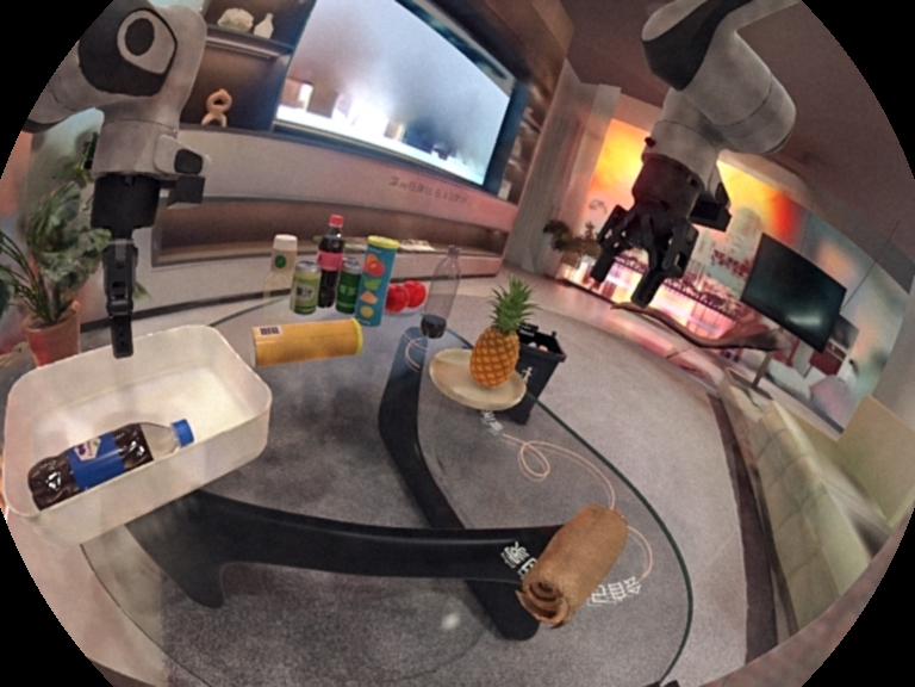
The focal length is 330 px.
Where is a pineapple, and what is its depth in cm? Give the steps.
Location: (487, 357)
Edge pixels: (476, 381), (525, 286)
Span in pixels = sqrt((525 - 476)^2 + (381 - 286)^2) = 107 px
Real span: about 20.3 cm
Distance = focal length * real span / span in pixels = 330 * 20.3 / 107 = 62.6 cm
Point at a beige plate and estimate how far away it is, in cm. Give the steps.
Location: (470, 391)
Edge pixels: (431, 360), (519, 401)
Span in pixels = sqrt((519 - 431)^2 + (401 - 360)^2) = 97 px
Real span: about 19.5 cm
Distance = focal length * real span / span in pixels = 330 * 19.5 / 97 = 66.3 cm
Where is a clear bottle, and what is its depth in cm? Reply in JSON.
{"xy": [285, 295], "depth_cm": 55.4}
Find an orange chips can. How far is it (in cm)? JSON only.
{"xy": [274, 339], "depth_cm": 48.5}
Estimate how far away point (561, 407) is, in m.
1.47
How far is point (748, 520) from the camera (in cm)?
92.7
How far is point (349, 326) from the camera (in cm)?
58.7
